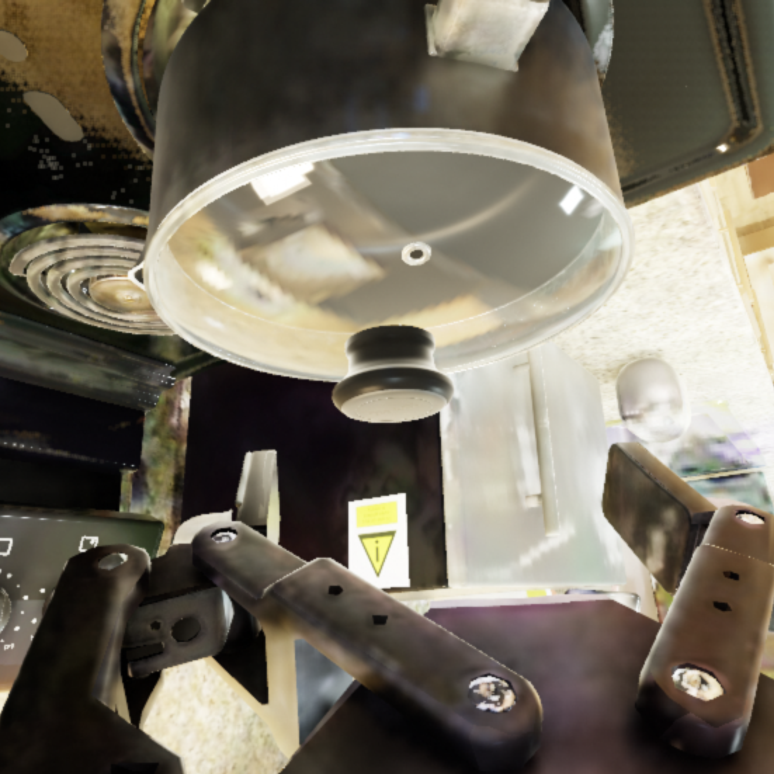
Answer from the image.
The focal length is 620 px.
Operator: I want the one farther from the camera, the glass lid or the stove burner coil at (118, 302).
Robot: stove burner coil
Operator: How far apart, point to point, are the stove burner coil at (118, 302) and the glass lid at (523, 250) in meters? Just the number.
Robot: 0.337
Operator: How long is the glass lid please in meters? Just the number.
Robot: 0.199
